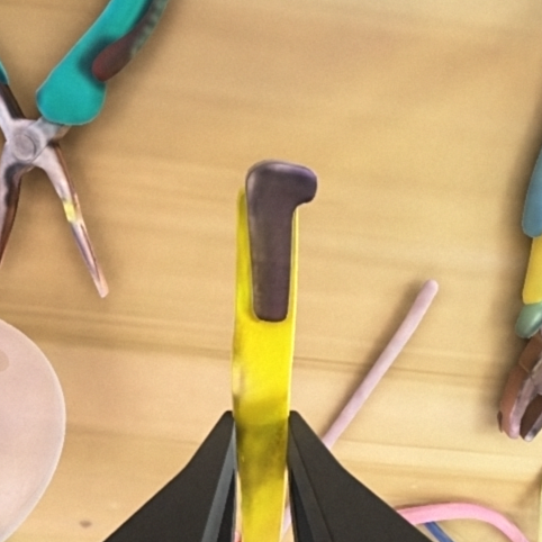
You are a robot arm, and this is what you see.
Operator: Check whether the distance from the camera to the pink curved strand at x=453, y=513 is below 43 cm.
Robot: yes
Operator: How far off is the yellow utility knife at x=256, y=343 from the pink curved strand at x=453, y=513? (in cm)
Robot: about 22.2 cm
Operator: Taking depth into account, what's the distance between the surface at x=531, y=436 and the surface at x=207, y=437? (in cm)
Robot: about 20.0 cm
